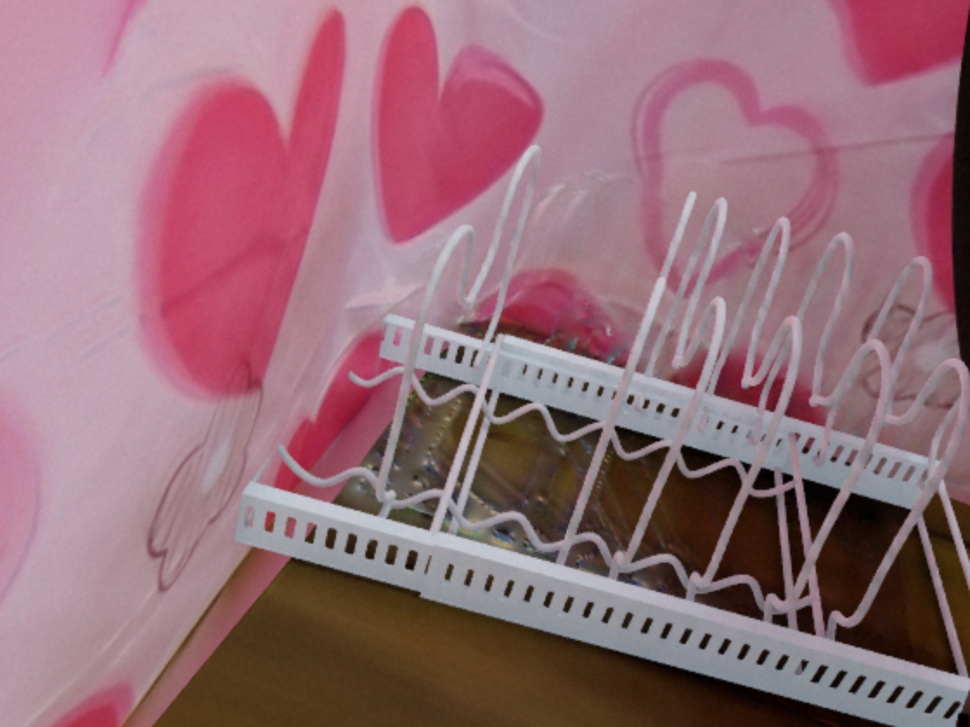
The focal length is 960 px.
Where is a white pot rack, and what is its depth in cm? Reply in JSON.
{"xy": [915, 488], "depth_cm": 62.1}
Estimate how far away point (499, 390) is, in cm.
60.5
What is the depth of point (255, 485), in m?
0.448
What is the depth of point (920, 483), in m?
0.613
